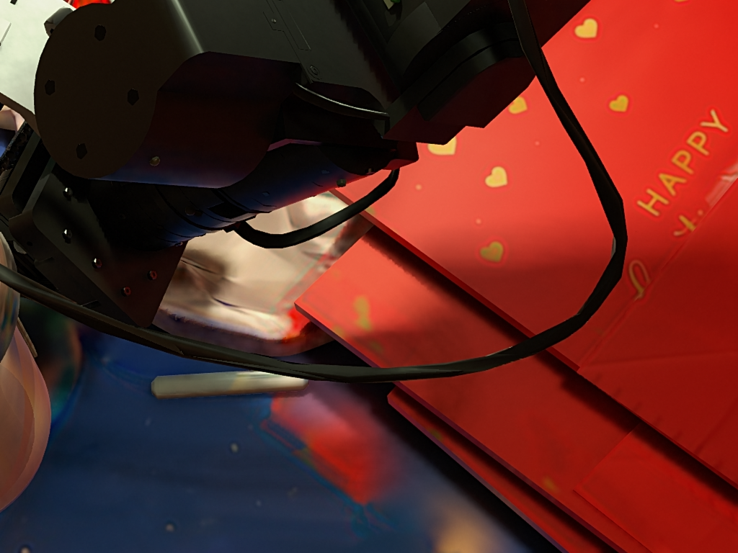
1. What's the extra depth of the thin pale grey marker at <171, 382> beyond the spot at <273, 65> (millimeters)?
It's 206 mm deeper.
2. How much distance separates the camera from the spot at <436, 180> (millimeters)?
It's roughly 945 mm from the lens.
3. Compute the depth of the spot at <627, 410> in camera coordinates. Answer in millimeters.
It's 918 mm away.
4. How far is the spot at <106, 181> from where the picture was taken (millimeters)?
That's 863 mm.
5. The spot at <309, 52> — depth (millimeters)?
I'd say 784 mm.
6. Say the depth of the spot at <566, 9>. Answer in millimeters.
Its depth is about 795 mm.
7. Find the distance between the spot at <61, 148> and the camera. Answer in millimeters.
Close to 776 mm.
